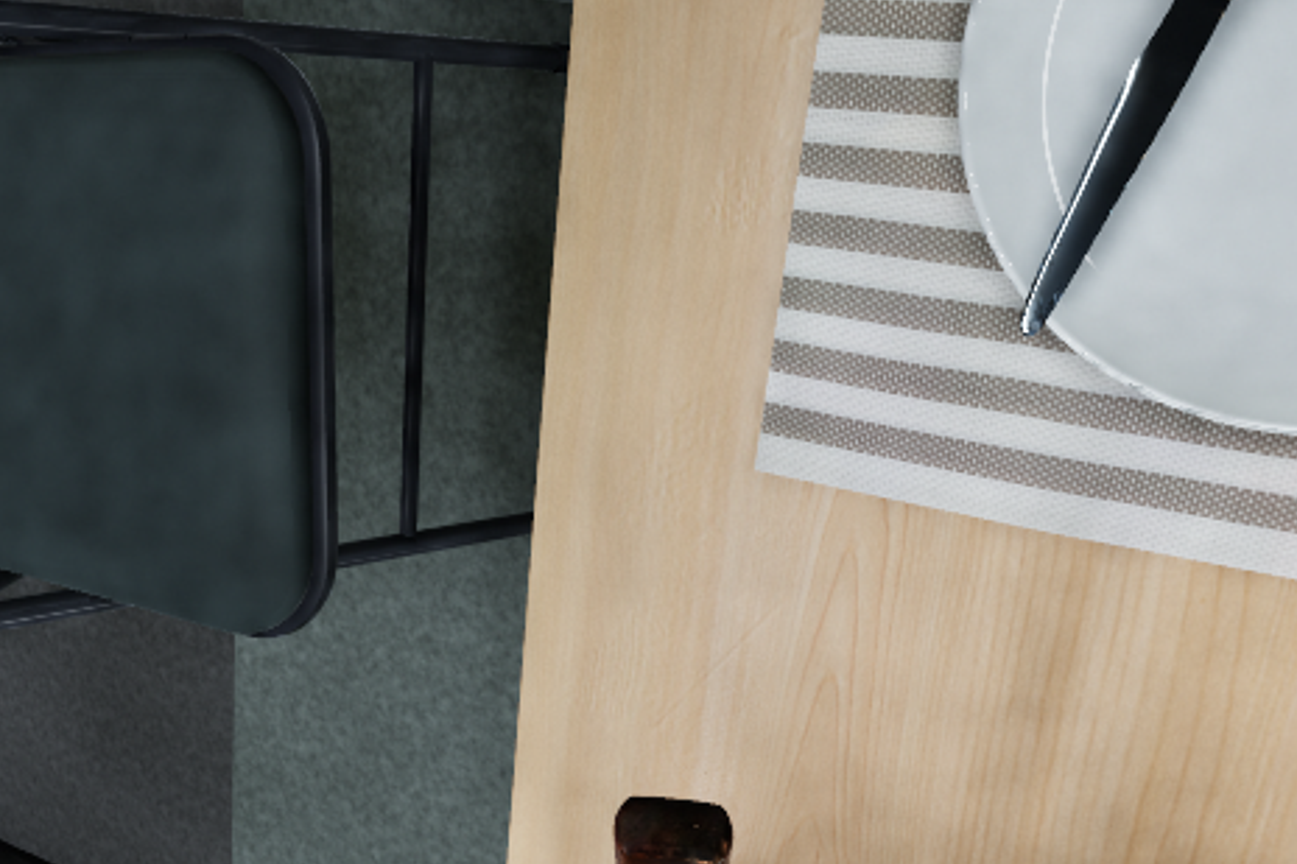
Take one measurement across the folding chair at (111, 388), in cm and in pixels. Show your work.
Physical size ≈ 40.5 cm
Edge pixels: (111, 9), (111, 608)
Apparent size = 608 - 9 = 599 px
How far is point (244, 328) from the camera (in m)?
0.758
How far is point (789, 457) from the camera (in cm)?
44.6
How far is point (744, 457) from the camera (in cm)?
45.6
